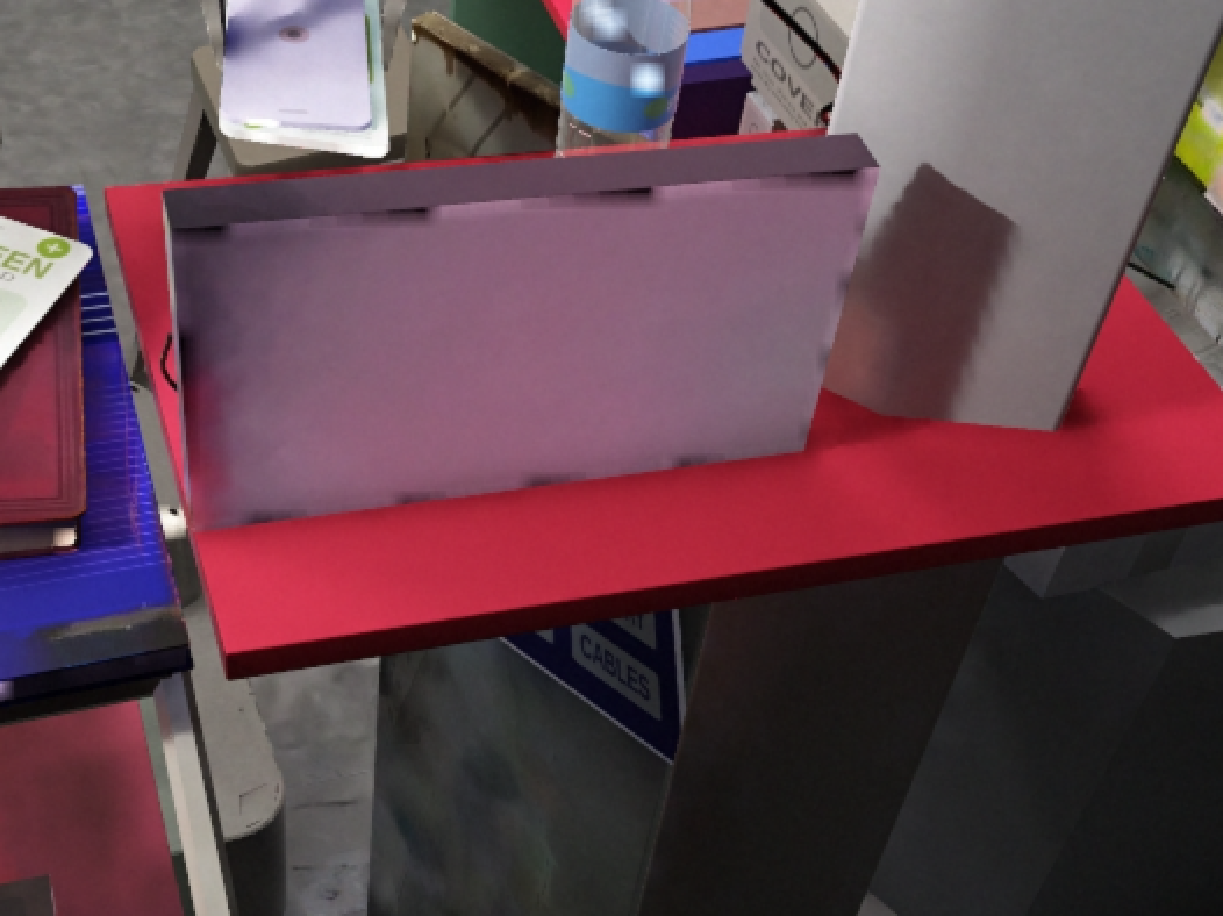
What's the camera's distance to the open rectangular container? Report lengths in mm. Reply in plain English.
Along the camera's viewing axis, the open rectangular container is 676 mm out.
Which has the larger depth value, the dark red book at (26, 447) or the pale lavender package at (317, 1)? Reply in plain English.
Of the dark red book at (26, 447) and the pale lavender package at (317, 1), the one with the larger depth is the pale lavender package.
